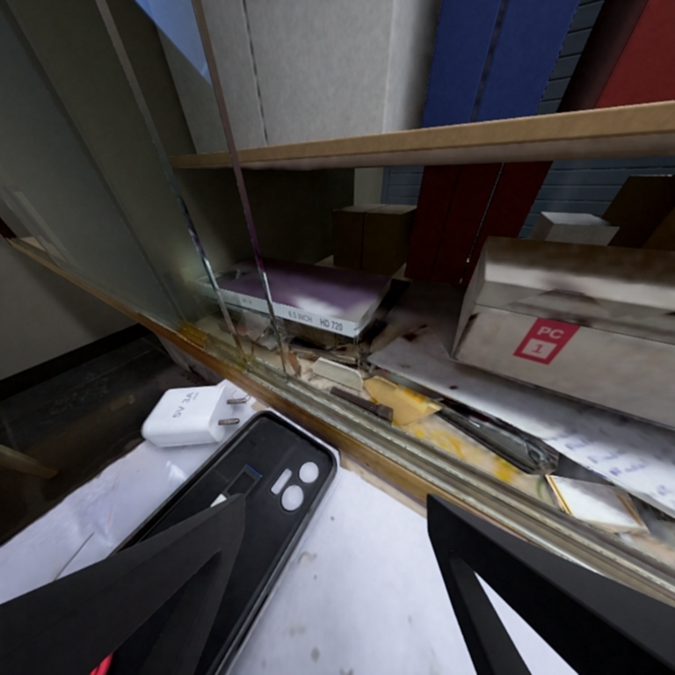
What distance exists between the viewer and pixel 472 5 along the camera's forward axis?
0.100 m

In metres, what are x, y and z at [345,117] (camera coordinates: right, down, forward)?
(0.005, -0.141, 0.132)

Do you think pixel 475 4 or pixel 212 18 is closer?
pixel 475 4

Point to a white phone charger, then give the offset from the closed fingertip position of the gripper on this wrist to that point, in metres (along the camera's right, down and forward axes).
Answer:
(172,423), offset (-0.117, -0.001, 0.074)

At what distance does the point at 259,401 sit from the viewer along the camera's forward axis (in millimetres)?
195

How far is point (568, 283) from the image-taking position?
10.4 cm

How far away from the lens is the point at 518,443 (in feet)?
0.430

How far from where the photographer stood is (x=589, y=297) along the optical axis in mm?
94

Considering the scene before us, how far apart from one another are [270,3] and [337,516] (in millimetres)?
310

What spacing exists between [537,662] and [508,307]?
15.8 cm

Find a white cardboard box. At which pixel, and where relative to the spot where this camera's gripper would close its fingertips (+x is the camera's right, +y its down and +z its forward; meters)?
(615,280), offset (0.142, -0.091, 0.031)

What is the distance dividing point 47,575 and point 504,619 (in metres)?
0.234

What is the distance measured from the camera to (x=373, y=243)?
0.369m

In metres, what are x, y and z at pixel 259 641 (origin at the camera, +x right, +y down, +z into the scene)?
(-0.035, 0.138, 0.094)

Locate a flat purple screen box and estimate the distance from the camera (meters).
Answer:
[306, 302], 0.189 meters

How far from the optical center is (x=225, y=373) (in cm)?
21.0

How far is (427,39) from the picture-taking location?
0.452 feet

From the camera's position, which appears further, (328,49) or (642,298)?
(328,49)

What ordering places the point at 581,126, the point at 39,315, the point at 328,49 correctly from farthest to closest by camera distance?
the point at 39,315 → the point at 328,49 → the point at 581,126

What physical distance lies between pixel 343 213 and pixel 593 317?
0.362 m
